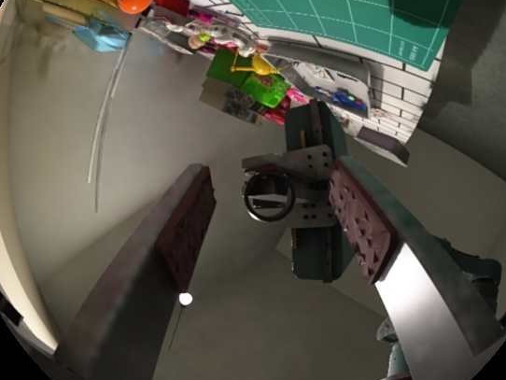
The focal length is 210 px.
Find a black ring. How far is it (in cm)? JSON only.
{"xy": [287, 210], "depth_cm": 8.7}
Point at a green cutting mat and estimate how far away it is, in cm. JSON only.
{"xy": [360, 3], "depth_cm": 15.9}
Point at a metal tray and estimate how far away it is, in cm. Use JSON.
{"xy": [350, 87], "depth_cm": 47.0}
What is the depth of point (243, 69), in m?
0.528
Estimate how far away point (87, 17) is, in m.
0.258
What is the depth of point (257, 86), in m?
0.596
